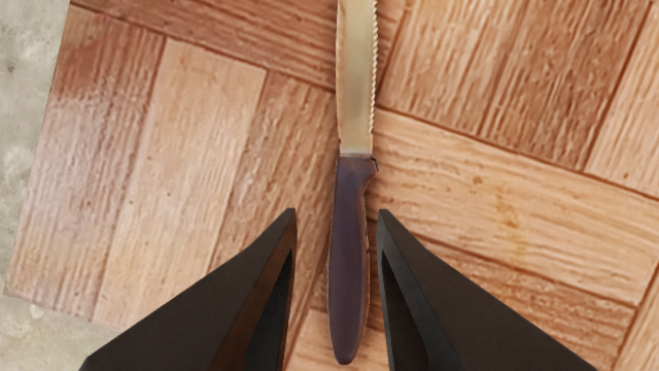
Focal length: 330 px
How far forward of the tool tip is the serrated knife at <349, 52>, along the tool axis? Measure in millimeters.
Looking down the gripper's axis, the fingertips are behind the serrated knife at <349, 52> by 60 mm.
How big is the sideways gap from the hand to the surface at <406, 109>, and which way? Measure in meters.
The lateral offset of the surface at <406, 109> from the gripper fingertips is 0.031 m right.
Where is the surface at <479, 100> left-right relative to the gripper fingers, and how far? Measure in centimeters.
Measured sideways from the fingers, the position of the surface at <479, 100> is 6.4 cm right.
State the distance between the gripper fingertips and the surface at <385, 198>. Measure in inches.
The surface at <385, 198> is located 1.6 in from the end effector's fingertips.
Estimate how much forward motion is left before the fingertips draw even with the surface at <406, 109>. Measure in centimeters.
The remaining forward travel before the fingers are even with the surface at <406, 109> is 5.3 cm.
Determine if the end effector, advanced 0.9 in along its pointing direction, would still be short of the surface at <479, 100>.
yep
